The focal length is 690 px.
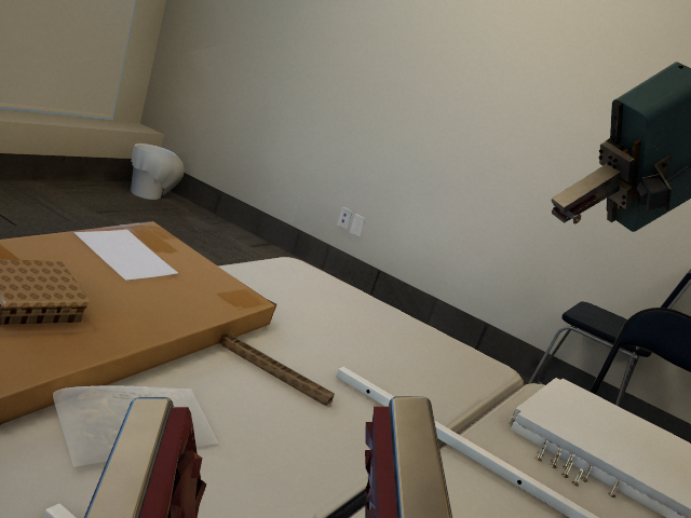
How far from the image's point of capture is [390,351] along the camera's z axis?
124.4 cm

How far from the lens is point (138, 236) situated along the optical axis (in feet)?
3.946

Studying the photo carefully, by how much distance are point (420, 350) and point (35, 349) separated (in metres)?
0.698

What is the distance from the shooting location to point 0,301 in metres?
0.827

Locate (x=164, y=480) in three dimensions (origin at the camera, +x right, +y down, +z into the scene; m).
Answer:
(-0.021, 0.025, 0.079)

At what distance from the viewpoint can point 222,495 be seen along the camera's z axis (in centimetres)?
73.9

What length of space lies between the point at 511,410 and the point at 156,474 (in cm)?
114.3

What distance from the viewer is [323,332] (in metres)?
1.232

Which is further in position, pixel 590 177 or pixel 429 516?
pixel 590 177

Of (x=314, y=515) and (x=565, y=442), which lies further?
(x=565, y=442)

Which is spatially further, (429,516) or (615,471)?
(615,471)

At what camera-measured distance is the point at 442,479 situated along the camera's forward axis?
0.079 metres

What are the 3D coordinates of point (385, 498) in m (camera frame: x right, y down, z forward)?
(0.005, 0.027, 0.077)

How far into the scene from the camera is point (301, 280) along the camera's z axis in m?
1.463

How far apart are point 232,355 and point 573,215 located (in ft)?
1.924

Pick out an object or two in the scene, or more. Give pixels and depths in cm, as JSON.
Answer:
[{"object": "cardboard strip", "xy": [234, 343], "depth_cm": 105.3}, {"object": "square patterned cardboard", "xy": [52, 284], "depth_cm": 89.1}, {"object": "white furniture panel", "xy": [525, 485], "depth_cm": 92.7}, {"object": "cardboard spacer block", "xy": [10, 314], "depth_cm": 82.9}, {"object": "white paper sheet", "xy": [121, 253], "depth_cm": 112.1}, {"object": "white shelf panel", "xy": [641, 447], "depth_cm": 110.3}]

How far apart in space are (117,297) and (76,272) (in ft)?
0.249

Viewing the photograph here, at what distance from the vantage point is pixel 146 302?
3.330 feet
